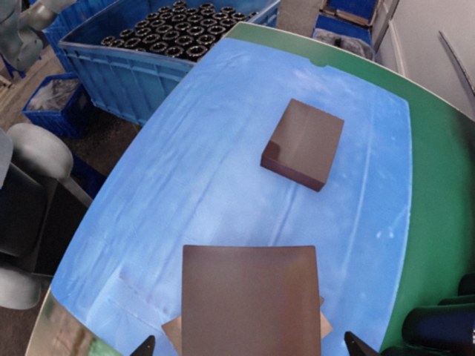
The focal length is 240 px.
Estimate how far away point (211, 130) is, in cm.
28.7
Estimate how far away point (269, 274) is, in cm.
12.0
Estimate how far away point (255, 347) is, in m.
0.102
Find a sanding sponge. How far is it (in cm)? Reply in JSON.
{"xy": [288, 156], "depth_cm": 23.9}
